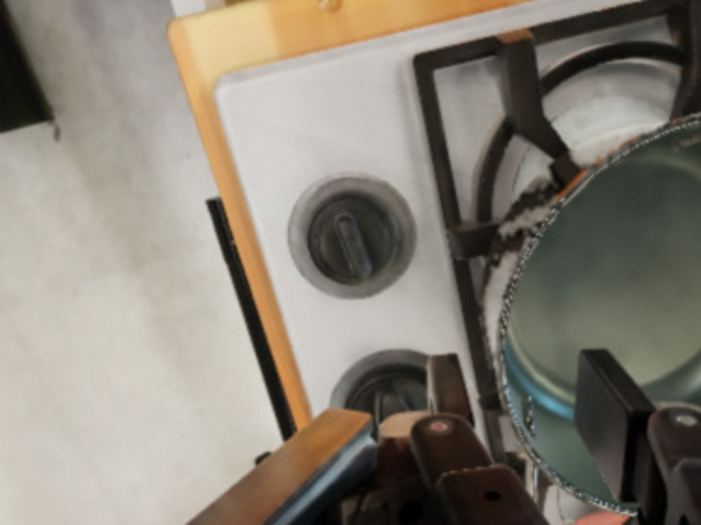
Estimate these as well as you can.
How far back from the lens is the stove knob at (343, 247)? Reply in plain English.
Looking through the camera, the stove knob at (343, 247) is about 253 millimetres away.
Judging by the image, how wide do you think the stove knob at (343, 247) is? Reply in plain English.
Side to side, the width of the stove knob at (343, 247) is about 36 millimetres.
